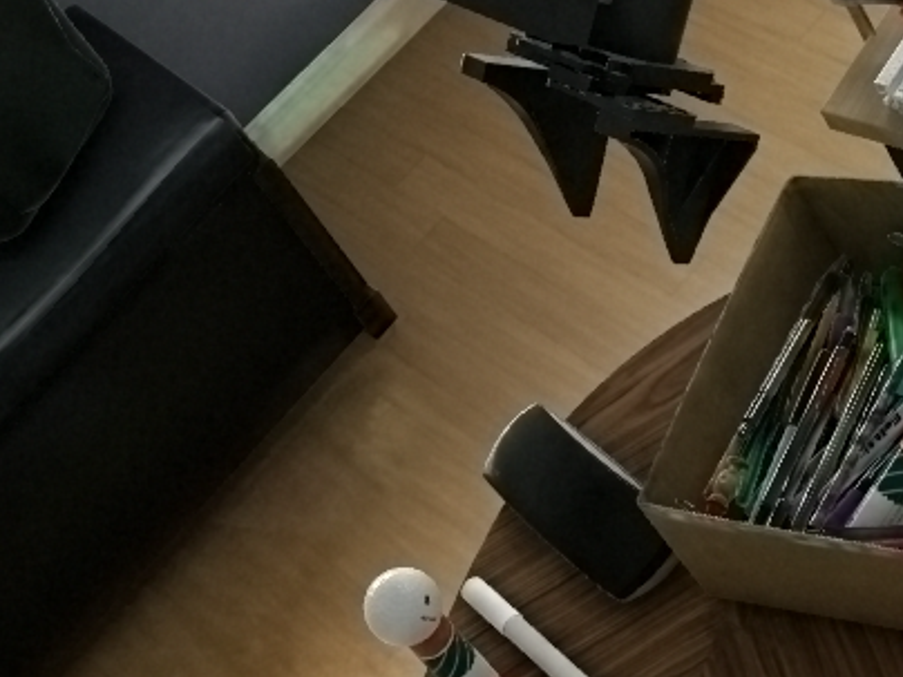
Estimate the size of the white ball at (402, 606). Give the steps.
Physical size ≈ 4.2 cm
Opposite edges: (364, 606), (442, 606)
Size in the image = 442 − 364 = 78 px
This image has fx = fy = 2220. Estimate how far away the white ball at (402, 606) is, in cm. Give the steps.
Depth = focal length × physical size / size in the image = 2220 × 4.2 / 78 = 119.5 cm
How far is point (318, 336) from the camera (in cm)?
281.0
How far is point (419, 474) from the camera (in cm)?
272.6
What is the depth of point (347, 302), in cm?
281.9
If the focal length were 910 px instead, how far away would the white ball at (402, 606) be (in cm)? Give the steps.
Depth = focal length × physical size / size in the image = 910 × 4.2 / 78 = 49.0 cm
